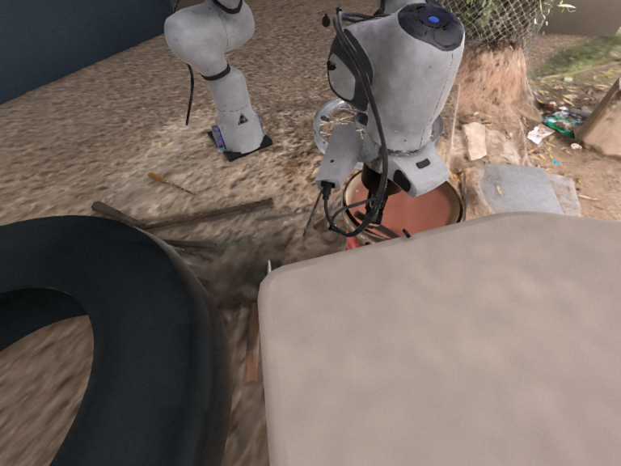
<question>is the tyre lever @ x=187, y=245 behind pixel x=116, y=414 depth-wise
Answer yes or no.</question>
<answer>yes</answer>
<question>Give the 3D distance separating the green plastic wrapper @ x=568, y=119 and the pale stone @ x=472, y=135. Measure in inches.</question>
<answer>26.8 inches</answer>
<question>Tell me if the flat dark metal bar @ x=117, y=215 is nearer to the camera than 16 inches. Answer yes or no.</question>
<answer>no</answer>
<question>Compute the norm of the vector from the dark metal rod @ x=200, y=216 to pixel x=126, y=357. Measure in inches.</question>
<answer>18.2 inches</answer>
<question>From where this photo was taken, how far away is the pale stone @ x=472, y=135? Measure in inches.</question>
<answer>43.9 inches</answer>
